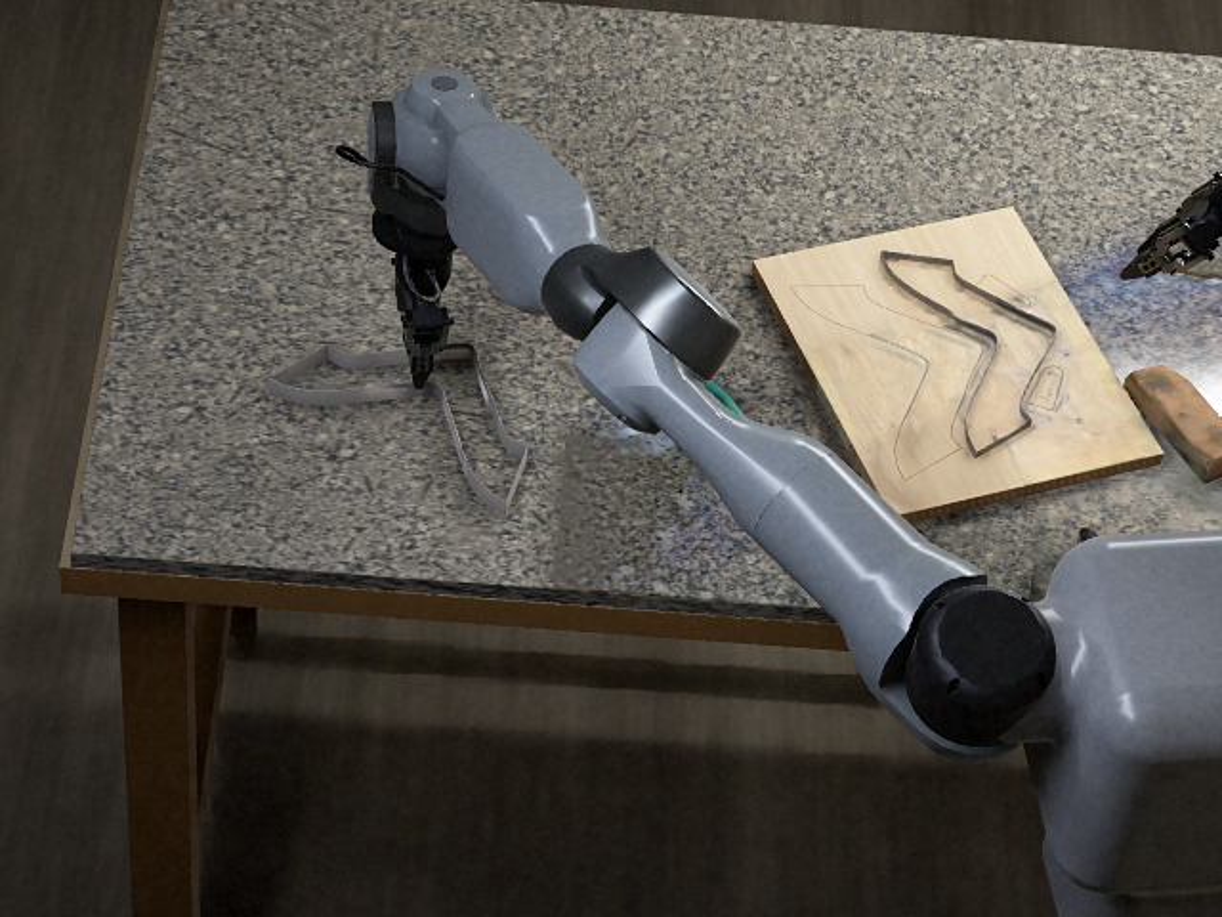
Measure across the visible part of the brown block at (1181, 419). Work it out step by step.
Actual size ≈ 5.1 cm
Endpoints: (1163, 435), (1206, 399)
Apparent size = √((1206 - 1163)² + (435 - 399)²) = 56 px
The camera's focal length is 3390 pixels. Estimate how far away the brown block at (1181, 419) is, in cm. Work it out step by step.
Depth = focal length × actual size / apparent size = 3390 × 5.1 / 56 = 308.7 cm
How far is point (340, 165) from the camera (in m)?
3.223
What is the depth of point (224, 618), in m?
3.715
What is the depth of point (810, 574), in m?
2.453
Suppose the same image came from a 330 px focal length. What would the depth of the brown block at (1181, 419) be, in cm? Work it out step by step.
Depth = focal length × actual size / apparent size = 330 × 5.1 / 56 = 30.1 cm
